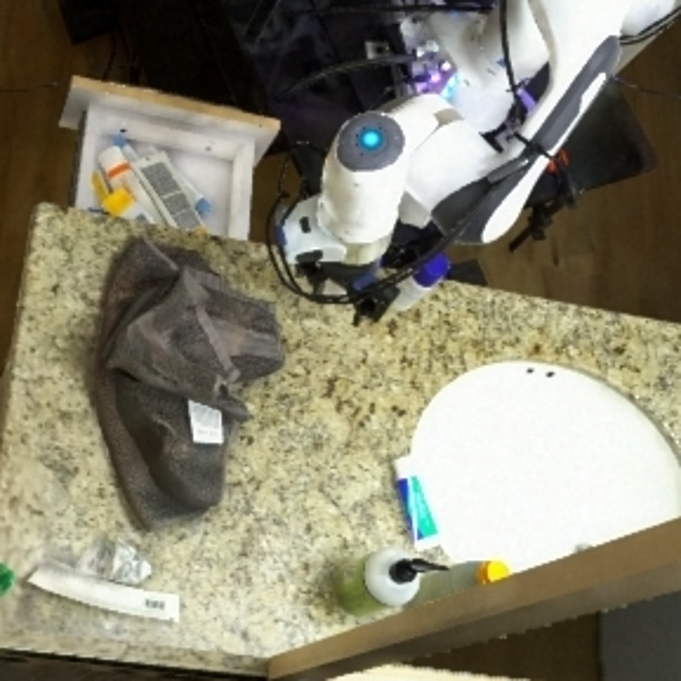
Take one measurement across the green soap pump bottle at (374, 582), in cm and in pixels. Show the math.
Physical size ~ 6.4 cm
Edge pixels: (364, 556), (386, 609)
Size in the image = sqrt((386 - 364)**2 + (609 - 556)**2) = 57 px
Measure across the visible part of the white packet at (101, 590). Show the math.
Physical size ~ 17.4 cm
Edge pixels: (35, 571), (178, 613)
Size in the image = sqrt((178 - 35)**2 + (613 - 571)**2) = 149 px
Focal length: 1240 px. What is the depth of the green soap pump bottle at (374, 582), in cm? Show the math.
Distance from the camera = focal length * physical size / size in the image = 1240 * 6.4 / 57 = 139.2 cm
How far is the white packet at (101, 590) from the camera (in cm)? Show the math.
Distance from the camera = focal length * physical size / size in the image = 1240 * 17.4 / 149 = 144.8 cm
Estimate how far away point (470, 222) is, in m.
1.261
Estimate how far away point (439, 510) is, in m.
1.736
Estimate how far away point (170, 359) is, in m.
1.456
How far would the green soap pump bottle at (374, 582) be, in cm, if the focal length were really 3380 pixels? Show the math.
Distance from the camera = focal length * physical size / size in the image = 3380 * 6.4 / 57 = 379.5 cm
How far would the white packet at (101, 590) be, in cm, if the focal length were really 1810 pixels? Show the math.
Distance from the camera = focal length * physical size / size in the image = 1810 * 17.4 / 149 = 211.4 cm
